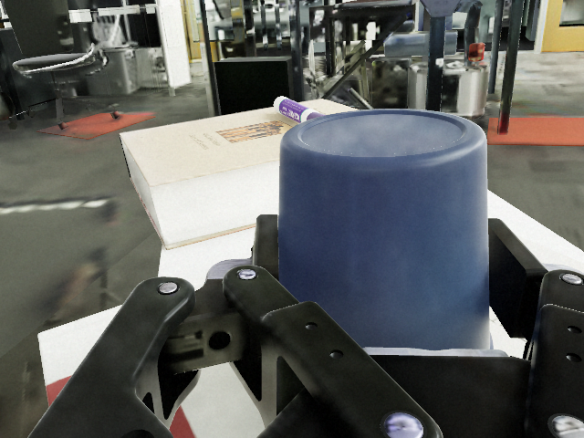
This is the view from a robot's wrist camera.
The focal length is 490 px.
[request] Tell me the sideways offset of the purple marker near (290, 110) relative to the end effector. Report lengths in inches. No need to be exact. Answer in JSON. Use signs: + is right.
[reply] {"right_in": -1}
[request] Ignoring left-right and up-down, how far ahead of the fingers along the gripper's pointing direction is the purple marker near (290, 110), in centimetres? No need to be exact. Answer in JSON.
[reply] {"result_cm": 34}
